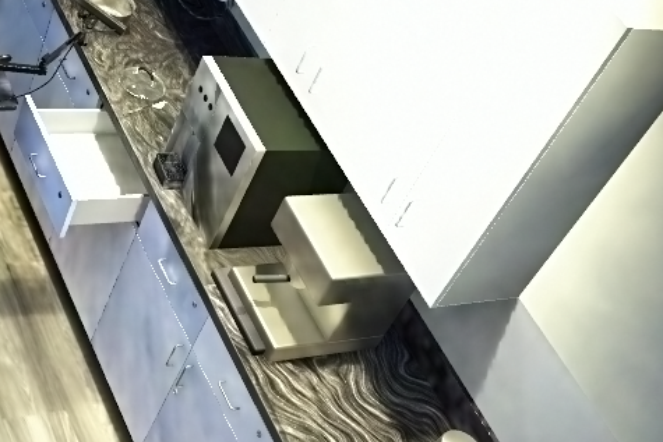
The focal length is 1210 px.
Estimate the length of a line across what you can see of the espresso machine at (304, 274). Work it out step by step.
Actual size: about 46.9 cm
Edges: (271, 221), (353, 351)
Apparent size = sqrt((353 - 271)^2 + (351 - 221)^2) = 154 px
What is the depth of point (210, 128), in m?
3.630
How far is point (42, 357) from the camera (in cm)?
433.0
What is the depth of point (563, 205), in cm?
302.1
